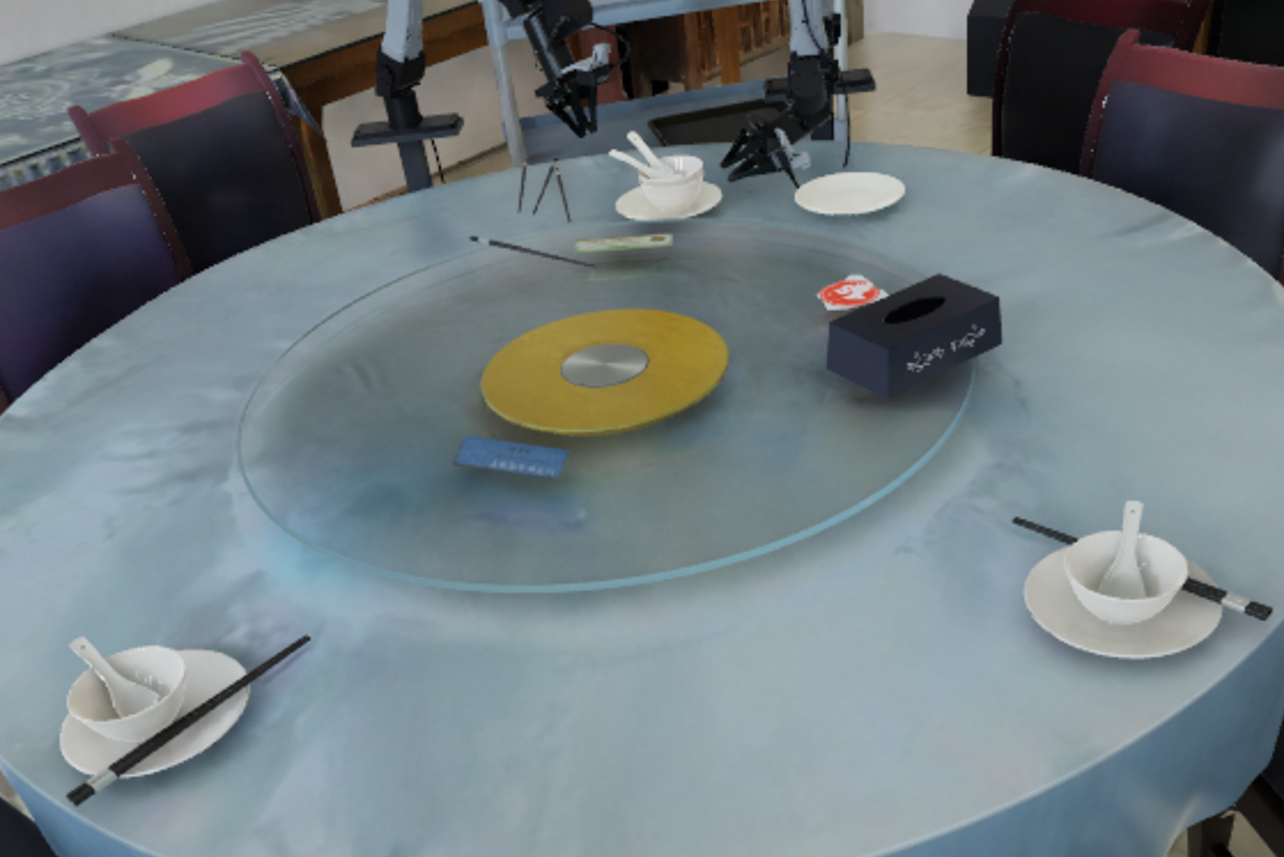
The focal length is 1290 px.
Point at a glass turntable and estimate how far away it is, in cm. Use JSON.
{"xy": [488, 377], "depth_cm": 173.7}
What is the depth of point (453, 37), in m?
3.61
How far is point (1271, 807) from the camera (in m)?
1.49
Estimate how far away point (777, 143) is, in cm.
215.0
